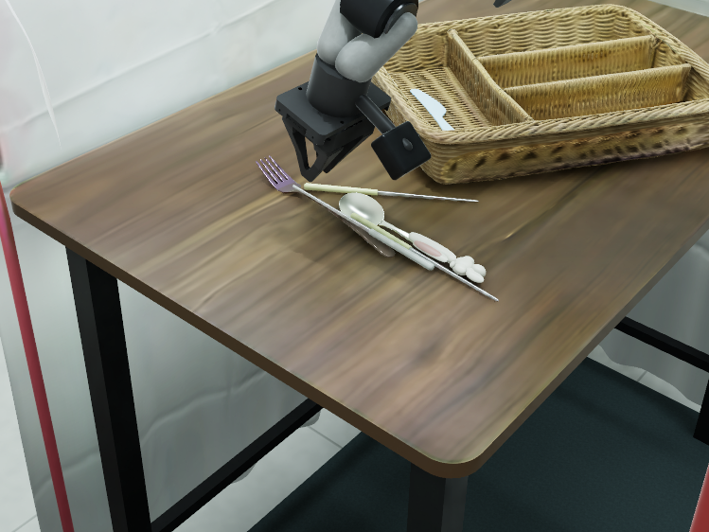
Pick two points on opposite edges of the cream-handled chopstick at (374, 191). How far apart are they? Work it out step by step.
Actual span ≈ 18.8 cm
Endpoints: (303, 186), (478, 200)
Span in pixels = sqrt((478 - 303)^2 + (200 - 186)^2) = 176 px
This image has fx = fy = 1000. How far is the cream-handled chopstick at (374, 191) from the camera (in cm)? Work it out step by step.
Distance = focal length * actual span / span in pixels = 1000 * 18.8 / 176 = 106.8 cm
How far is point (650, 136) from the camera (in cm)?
113.5
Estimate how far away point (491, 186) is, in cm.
109.3
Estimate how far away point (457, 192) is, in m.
1.08
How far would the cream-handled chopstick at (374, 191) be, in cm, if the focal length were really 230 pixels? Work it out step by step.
Distance = focal length * actual span / span in pixels = 230 * 18.8 / 176 = 24.6 cm
